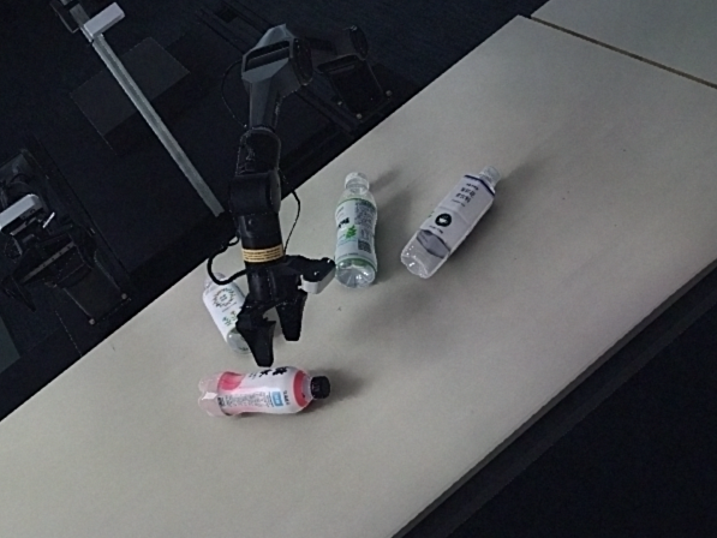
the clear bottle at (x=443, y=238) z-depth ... 1.50 m
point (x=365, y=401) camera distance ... 1.42 m
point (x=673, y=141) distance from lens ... 1.51 m
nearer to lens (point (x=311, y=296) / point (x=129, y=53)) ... point (x=311, y=296)
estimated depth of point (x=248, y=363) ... 1.56 m
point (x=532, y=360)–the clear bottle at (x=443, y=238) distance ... 0.25 m
